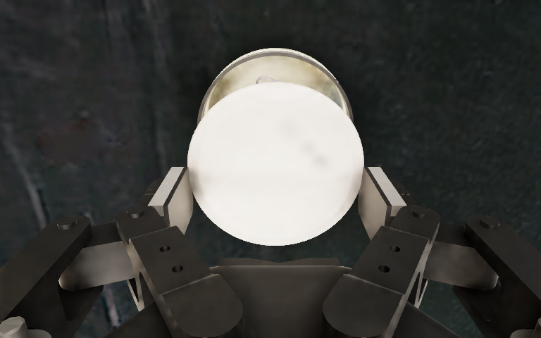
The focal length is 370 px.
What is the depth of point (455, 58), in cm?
18.0
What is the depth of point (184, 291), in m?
0.072
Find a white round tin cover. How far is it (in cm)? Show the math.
Pixel: (273, 163)
Opposite edges: (187, 163), (364, 163)
Span in pixels = 364 - 187 = 177 px
Actual span: about 7.2 cm
Depth = focal length * actual span / span in pixels = 370 * 7.2 / 177 = 15.1 cm
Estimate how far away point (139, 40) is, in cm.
17.9
